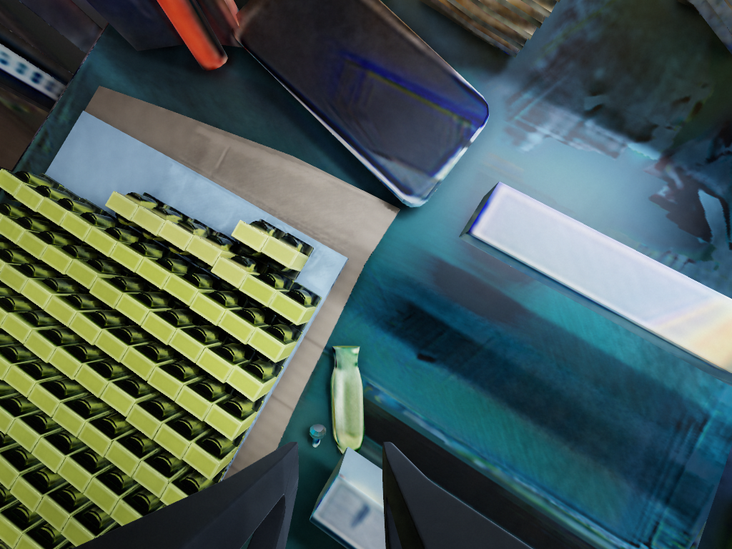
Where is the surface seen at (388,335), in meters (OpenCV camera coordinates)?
(0.014, 0.038, 0.173)

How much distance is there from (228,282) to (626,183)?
0.241 m

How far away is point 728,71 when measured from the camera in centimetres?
16.6

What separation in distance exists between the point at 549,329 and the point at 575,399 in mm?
41

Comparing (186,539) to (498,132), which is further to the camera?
(498,132)

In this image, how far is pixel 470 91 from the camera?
167mm

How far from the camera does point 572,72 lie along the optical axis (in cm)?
17.5

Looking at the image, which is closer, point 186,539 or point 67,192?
point 186,539

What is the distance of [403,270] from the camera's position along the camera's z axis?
175 mm

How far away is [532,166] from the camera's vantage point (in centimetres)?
17.3

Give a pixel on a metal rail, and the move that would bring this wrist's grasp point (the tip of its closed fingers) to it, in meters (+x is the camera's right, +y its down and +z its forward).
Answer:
(616, 266), offset (0.092, -0.063, 0.003)

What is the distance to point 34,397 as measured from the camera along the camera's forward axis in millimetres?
162

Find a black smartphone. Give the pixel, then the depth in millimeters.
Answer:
[404, 99], 170 millimeters

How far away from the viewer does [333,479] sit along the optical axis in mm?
117

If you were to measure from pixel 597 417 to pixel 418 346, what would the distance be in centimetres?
10.7

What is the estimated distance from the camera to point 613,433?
157 millimetres

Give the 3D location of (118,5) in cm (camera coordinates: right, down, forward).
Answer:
(-15.6, -16.9, 17.5)

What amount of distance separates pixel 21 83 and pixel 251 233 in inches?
10.83

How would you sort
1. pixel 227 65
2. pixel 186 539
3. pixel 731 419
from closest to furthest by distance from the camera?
1. pixel 186 539
2. pixel 731 419
3. pixel 227 65

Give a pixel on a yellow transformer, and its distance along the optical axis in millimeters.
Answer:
(148, 217), 164 millimeters
